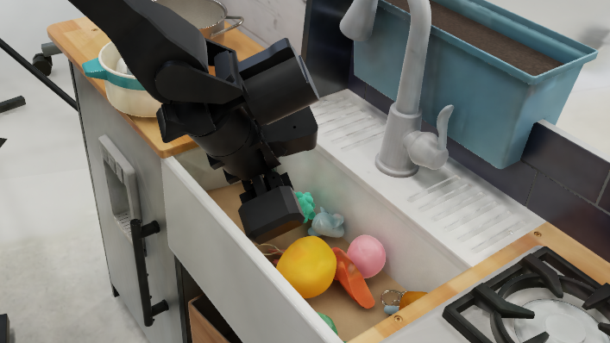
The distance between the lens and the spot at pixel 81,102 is 38.8 in.
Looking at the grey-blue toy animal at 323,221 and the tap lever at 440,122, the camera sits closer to the tap lever.
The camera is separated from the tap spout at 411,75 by 25.1 in.
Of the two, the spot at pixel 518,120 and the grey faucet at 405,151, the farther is the grey faucet at 405,151.
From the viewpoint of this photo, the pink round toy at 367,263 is 26.8 in away.
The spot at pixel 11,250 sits 53.7 in from the camera.
